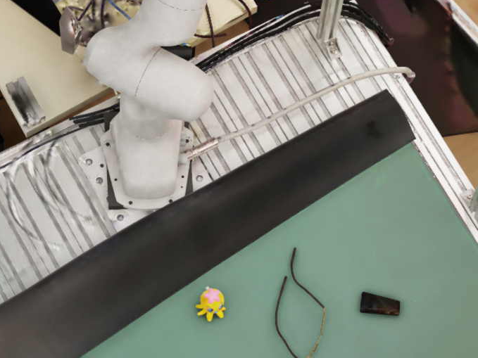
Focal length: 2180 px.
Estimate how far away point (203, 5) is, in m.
3.963
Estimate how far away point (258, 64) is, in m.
4.513
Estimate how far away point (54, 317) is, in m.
4.265
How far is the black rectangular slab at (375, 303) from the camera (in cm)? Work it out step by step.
True size ≈ 7.8 cm
Edge pixels: (360, 302), (399, 305)
Size in the image = √((399 - 360)² + (305 - 302)²) = 39 px
Depth = focal length · true size / size in the image = 2180 · 7.8 / 39 = 436.0 cm
